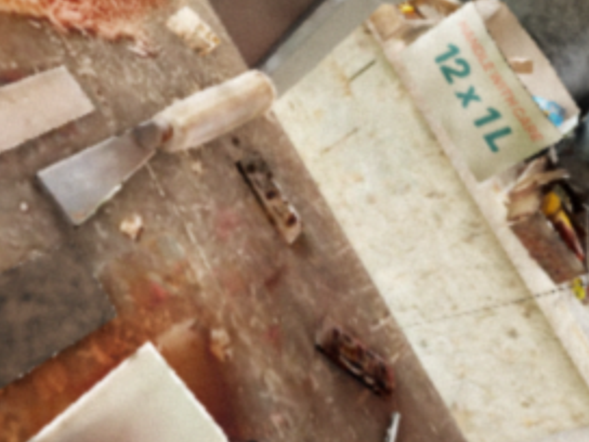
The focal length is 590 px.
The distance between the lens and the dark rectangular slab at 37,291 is 1.1 ft.
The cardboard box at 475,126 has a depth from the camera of 4.3 ft.
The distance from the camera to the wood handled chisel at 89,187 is 1.2 ft.
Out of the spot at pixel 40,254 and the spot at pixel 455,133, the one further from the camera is the spot at pixel 455,133.
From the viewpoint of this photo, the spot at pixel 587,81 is 4.7 ft away.
